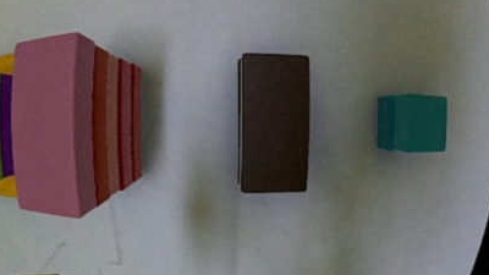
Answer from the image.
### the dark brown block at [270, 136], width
approx. 1.1 inches

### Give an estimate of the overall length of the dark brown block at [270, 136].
approx. 2.3 inches

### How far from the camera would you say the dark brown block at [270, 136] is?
approx. 4.4 inches

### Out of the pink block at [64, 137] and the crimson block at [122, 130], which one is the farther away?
the crimson block

